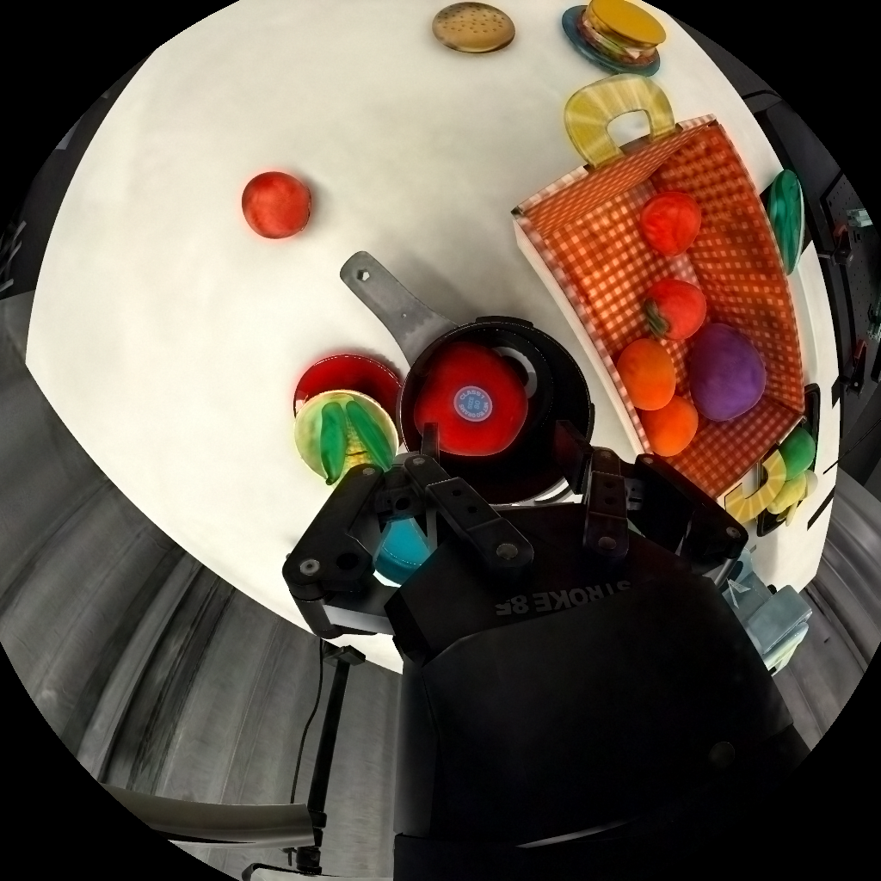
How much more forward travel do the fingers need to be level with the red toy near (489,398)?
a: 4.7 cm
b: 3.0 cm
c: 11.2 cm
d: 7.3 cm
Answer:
b
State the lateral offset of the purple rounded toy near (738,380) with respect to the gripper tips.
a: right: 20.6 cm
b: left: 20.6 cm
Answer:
a
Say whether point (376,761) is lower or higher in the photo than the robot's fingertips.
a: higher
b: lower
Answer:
b
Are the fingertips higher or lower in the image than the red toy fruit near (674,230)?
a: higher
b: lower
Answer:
b
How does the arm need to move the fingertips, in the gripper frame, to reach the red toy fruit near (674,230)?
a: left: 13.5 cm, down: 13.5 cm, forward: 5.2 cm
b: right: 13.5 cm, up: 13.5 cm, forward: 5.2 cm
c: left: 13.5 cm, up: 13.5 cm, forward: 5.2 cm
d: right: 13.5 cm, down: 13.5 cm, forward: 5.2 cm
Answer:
b
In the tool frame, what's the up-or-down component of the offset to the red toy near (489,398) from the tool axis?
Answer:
Up: 0.9 cm.
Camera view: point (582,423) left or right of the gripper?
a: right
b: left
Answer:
a
